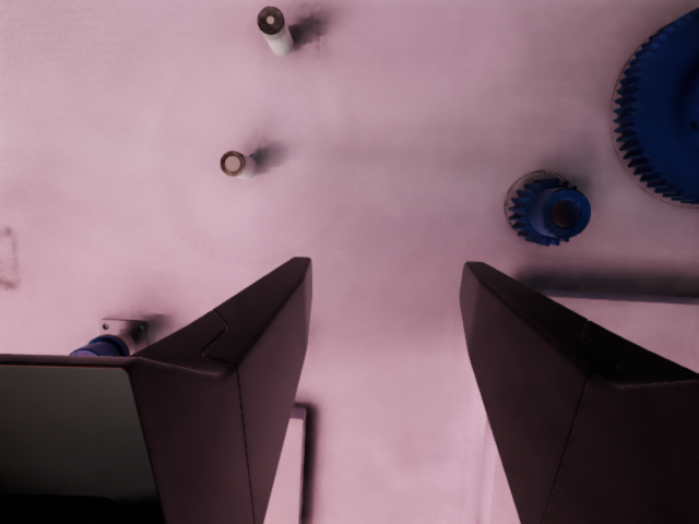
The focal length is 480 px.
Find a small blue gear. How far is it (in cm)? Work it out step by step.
Pixel: (532, 224)
Endpoints: (510, 216), (590, 207)
Apparent span = √((590 - 510)² + (216 - 207)²) = 81 px
Actual span ≈ 2.6 cm
Distance from the camera = focal length · actual span / apparent span = 480 · 2.6 / 81 = 15.4 cm
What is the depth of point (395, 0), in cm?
15.8
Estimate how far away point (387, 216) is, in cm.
16.6
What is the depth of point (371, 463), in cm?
17.8
